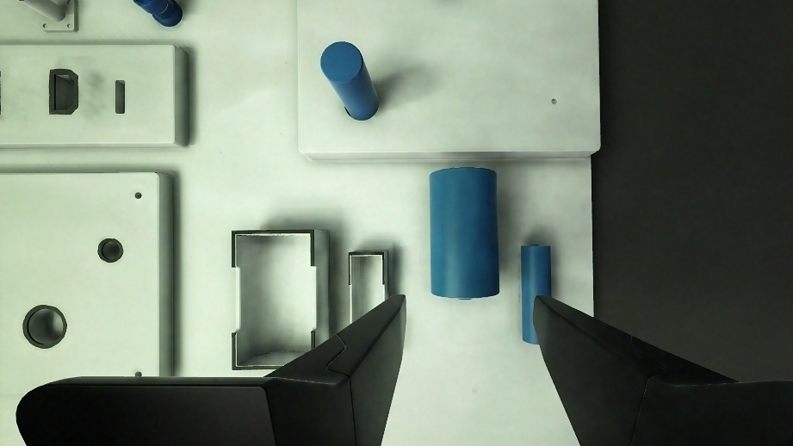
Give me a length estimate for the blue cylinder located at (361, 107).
Approx. 3.7 cm
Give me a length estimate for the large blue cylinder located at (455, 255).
Approx. 5.8 cm
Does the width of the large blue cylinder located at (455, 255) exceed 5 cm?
Nope
